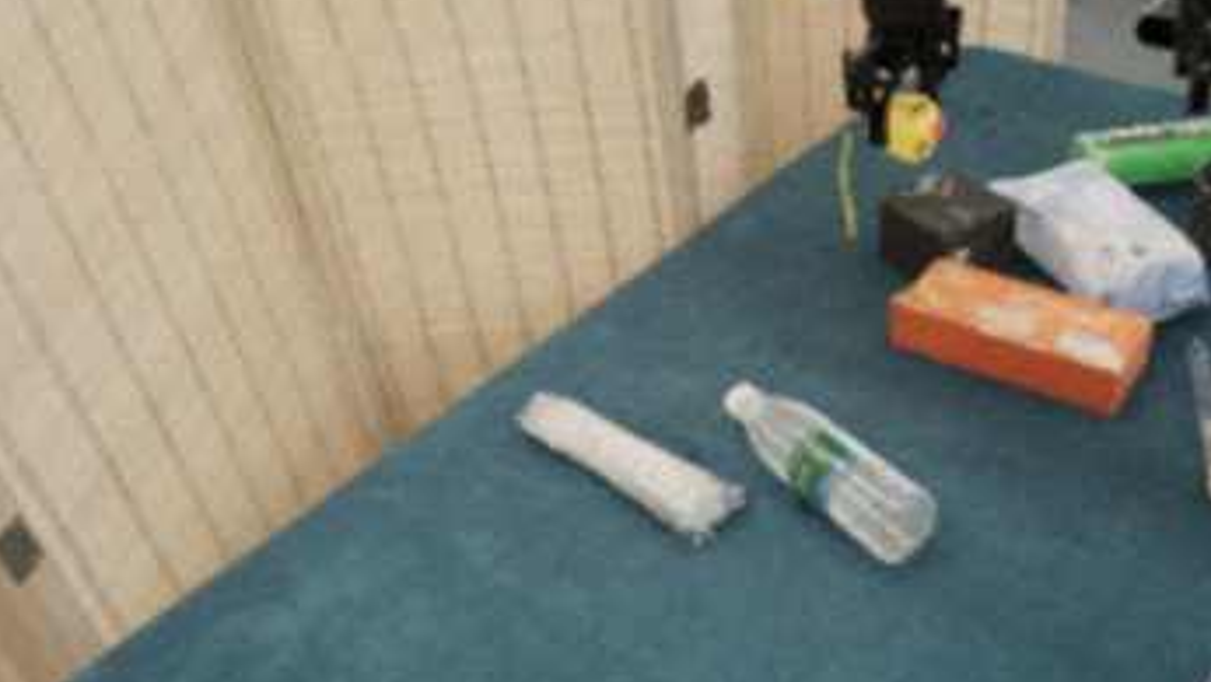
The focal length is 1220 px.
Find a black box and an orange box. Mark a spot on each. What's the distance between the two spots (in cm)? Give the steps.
Black box: at (978, 236), depth ≈ 123.3 cm
Orange box: at (1051, 341), depth ≈ 110.4 cm
Difference in the image plane ≈ 11.8 cm
Depth difference = 123.3 - 110.4 = 12.9 cm
Straight-line distance = sqrt(difference in the image plane^2 + depth difference^2) = sqrt(11.8^2 + 12.9^2) = 17.5 cm
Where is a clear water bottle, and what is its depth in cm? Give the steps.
Pixel: (848, 477)
Edges: (809, 499), (857, 441)
Apparent span = sqrt((857 - 809)^2 + (499 - 441)^2) = 75 px
True span ≈ 6.2 cm
Depth = focal length * true span / apparent span = 1220 * 6.2 / 75 = 100.9 cm
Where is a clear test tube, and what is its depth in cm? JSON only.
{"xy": [1209, 431], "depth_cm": 104.9}
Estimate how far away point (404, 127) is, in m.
1.272
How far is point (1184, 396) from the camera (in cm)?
111.3
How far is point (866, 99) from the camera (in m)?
1.072
